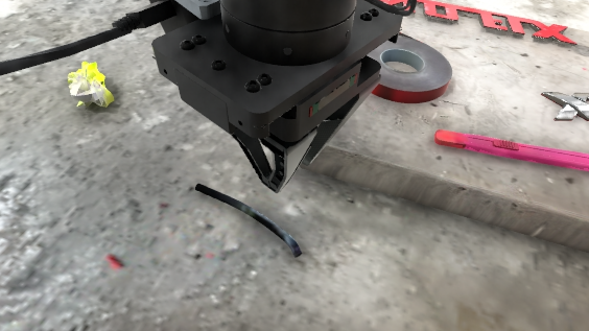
The camera is separated from the red letter word seen at (541, 31) by 0.416 metres.
A string stretched from the thin black stick seen at (218, 196) to the pink utility knife seen at (479, 142) would measure 0.209 metres.
The depth at the thin black stick seen at (218, 196) is 0.311 metres.
